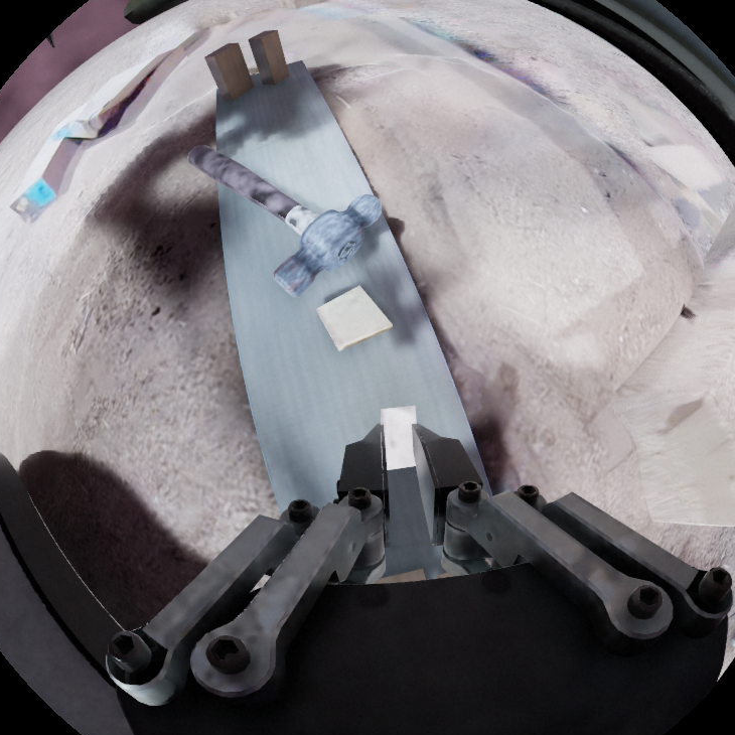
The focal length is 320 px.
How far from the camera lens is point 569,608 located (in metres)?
0.031

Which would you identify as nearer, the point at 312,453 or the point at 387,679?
the point at 387,679

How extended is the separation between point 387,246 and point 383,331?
0.070m

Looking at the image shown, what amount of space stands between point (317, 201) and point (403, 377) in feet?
0.536

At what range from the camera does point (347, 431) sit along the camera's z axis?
0.655 feet

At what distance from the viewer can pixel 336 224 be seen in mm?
201

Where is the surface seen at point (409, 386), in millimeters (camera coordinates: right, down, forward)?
(27, 12, 204)

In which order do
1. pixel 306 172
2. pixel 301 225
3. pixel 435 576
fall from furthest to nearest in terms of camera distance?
pixel 306 172, pixel 301 225, pixel 435 576

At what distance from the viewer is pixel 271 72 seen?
276 millimetres

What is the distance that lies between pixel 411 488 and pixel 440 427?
0.043 meters

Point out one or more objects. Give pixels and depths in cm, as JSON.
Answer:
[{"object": "ball peen hammer", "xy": [326, 248], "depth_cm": 20.0}, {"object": "small cream square slab", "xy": [344, 319], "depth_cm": 20.4}]

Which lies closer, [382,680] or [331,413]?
[382,680]

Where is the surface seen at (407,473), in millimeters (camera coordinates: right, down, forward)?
(25, 66, 191)

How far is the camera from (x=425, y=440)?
10.1cm

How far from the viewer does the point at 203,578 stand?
0.036 metres

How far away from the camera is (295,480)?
194 mm

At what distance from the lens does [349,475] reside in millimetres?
82

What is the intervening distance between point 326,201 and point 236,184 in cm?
8.4
